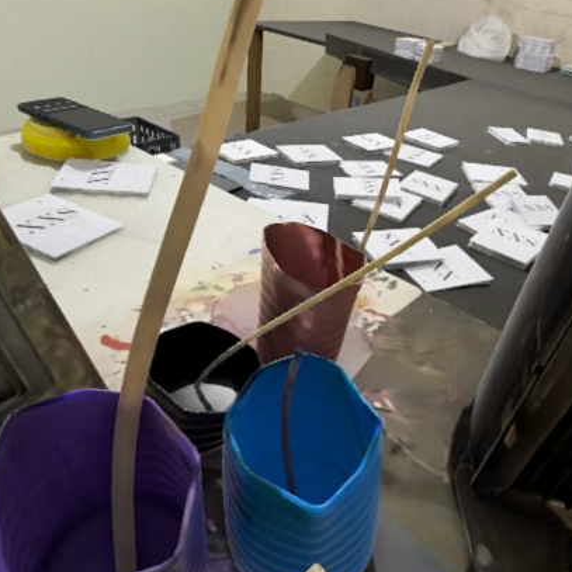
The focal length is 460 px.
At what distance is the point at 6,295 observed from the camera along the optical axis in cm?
27.7

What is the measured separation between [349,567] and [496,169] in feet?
3.36

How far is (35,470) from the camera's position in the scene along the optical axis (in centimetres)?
19.1

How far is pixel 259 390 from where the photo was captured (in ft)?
0.71

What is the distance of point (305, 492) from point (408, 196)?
2.306ft

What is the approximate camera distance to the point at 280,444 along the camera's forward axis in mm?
268

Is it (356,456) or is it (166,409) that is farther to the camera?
(166,409)

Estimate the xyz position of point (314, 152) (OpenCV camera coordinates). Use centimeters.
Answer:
(6.5, -28.1, 99.0)

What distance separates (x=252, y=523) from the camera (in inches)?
7.40

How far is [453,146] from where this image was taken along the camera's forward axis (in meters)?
1.17

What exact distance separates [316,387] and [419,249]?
49.6 centimetres

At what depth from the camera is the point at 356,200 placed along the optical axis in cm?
82.4

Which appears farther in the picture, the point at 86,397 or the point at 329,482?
the point at 329,482

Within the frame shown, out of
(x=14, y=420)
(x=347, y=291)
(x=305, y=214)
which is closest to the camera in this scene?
(x=14, y=420)

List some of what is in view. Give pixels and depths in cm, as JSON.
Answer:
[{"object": "white printed card", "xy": [37, 222], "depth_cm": 51.0}, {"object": "tan stirring stick", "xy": [401, 131], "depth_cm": 34.4}]

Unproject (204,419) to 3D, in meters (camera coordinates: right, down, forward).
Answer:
(-0.046, 0.077, 0.263)

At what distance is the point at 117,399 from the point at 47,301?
12.9cm

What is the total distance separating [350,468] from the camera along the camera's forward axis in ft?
0.85
